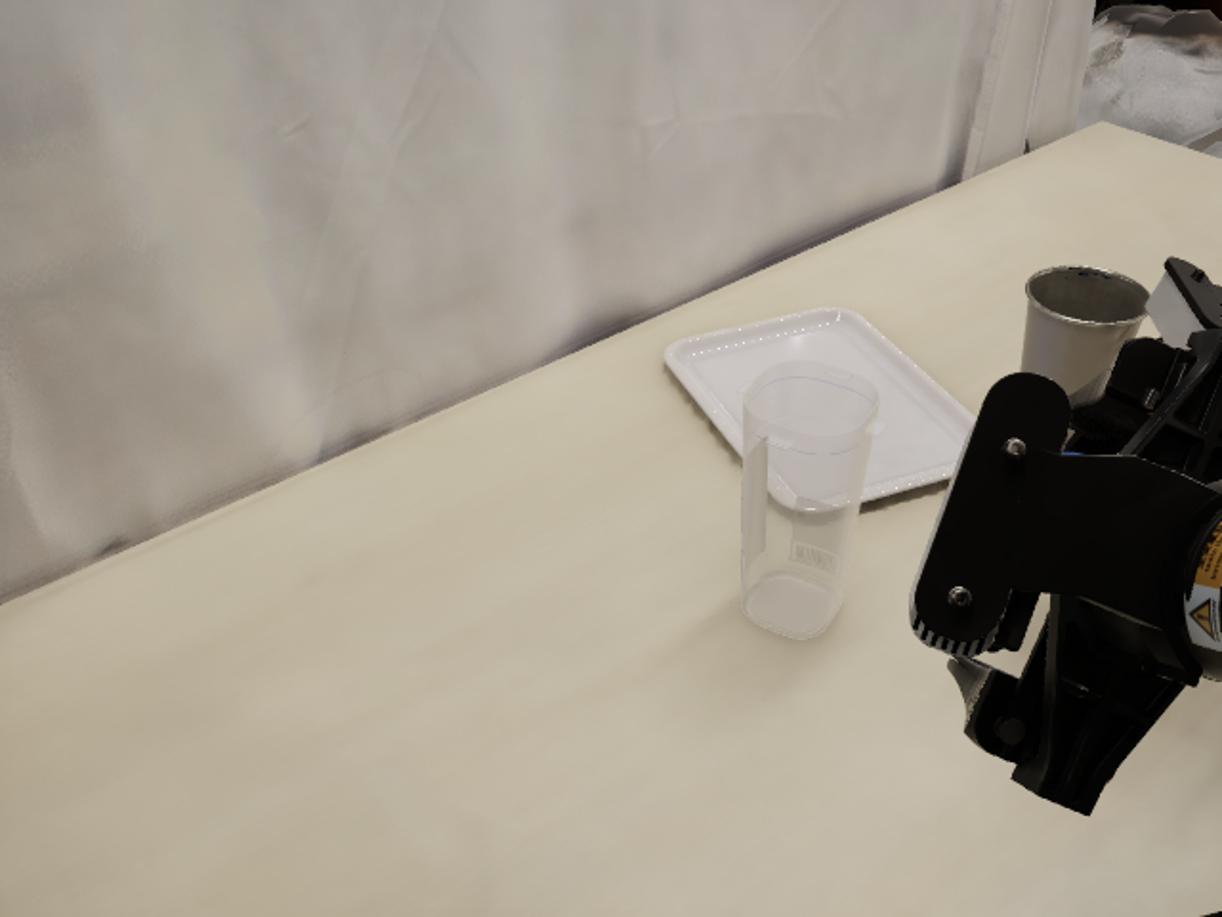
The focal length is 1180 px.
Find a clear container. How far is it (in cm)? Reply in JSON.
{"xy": [787, 469], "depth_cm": 67.6}
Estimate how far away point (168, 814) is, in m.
0.664
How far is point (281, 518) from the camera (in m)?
0.870
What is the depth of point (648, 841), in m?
0.643
